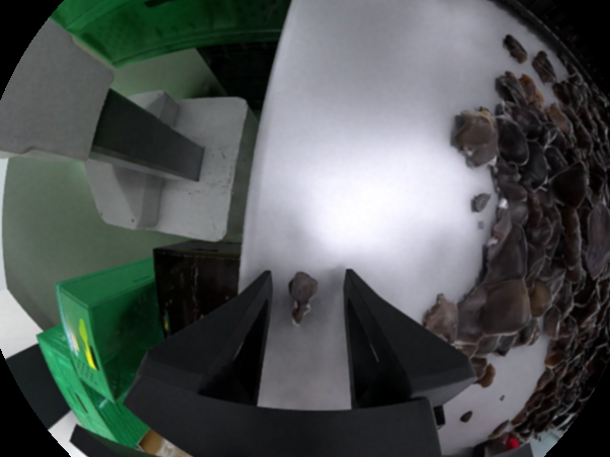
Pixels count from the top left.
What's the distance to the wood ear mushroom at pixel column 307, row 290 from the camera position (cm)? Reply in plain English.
Roughly 11.8 cm from the viewpoint.
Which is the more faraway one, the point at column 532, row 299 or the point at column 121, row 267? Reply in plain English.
the point at column 121, row 267
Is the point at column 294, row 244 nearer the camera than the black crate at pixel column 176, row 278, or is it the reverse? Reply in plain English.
The nearer one is the point at column 294, row 244.
